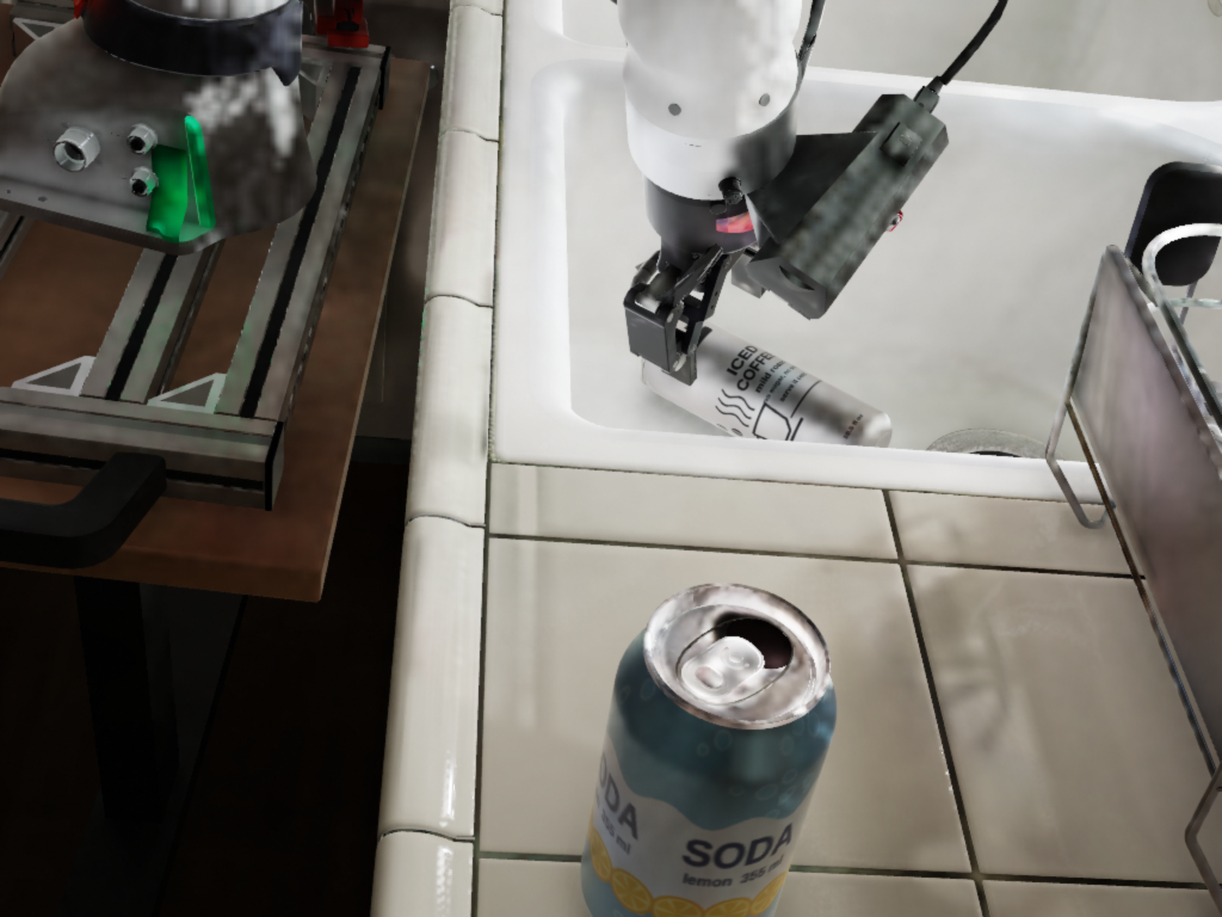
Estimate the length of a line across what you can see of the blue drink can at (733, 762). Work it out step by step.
True span ≈ 6.4 cm
Edges: (603, 738), (818, 778)
Span in pixels = √((818 - 603)² + (778 - 738)²) = 219 px
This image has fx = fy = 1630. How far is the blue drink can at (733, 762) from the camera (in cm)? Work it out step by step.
Distance from the camera = focal length × true span / span in pixels = 1630 × 6.4 / 219 = 47.6 cm
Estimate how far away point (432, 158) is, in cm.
167.0
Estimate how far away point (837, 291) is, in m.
0.81
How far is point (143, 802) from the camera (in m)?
1.49
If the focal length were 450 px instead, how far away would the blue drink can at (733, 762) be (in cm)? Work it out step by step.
Distance from the camera = focal length × true span / span in pixels = 450 × 6.4 / 219 = 13.2 cm
